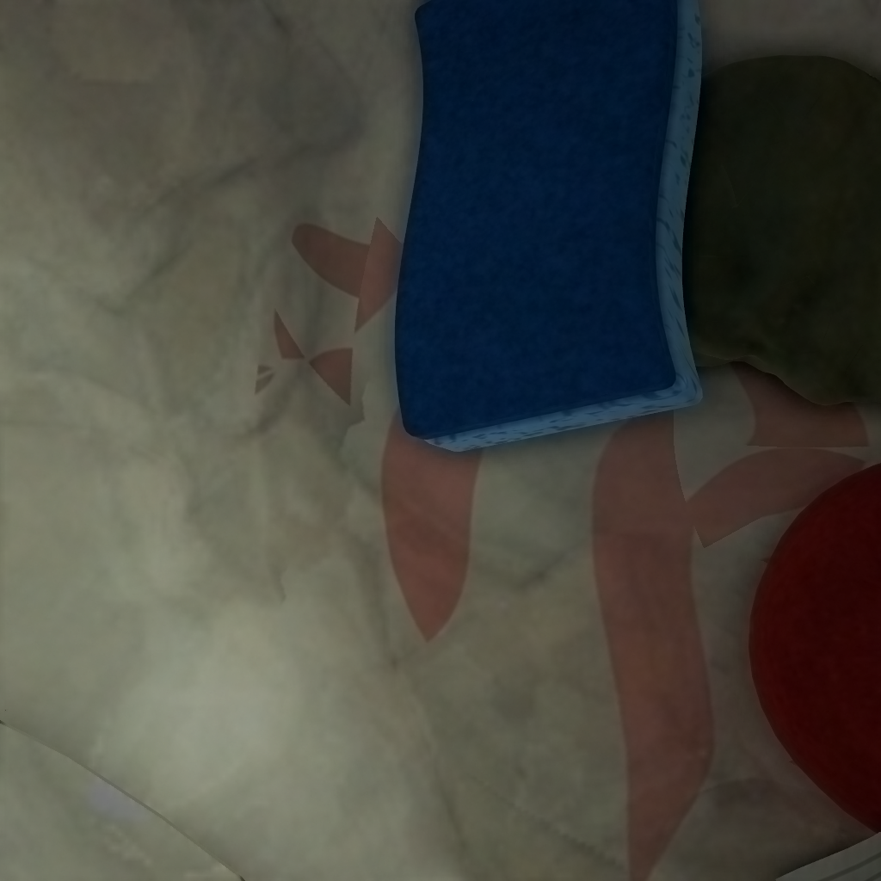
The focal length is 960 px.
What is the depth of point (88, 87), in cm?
20.5
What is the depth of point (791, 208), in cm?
20.5
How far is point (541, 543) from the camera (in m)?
0.235
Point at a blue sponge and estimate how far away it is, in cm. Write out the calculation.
Position in the image: (595, 120)
Opposite edges: (407, 225), (683, 225)
Size in the image = 683 − 407 = 276 px
True size ≈ 6.3 cm
Distance from the camera = focal length × true size / size in the image = 960 × 6.3 / 276 = 21.9 cm
